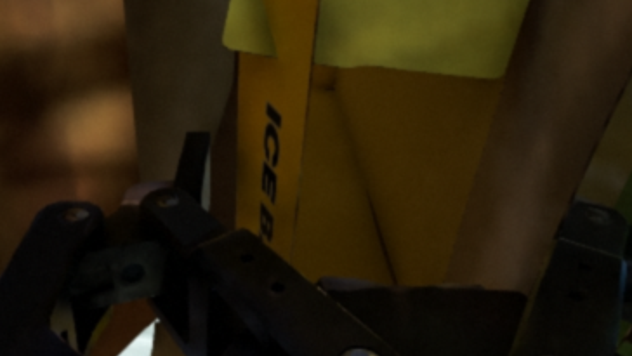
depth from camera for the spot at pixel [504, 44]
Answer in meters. ~0.129m
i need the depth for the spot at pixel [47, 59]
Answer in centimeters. ~11.8cm
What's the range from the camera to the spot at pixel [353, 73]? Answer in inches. ~12.5in
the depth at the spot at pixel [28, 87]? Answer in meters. ~0.115m
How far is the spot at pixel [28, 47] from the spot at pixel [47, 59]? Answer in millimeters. ~6mm
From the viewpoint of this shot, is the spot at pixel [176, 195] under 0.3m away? Yes
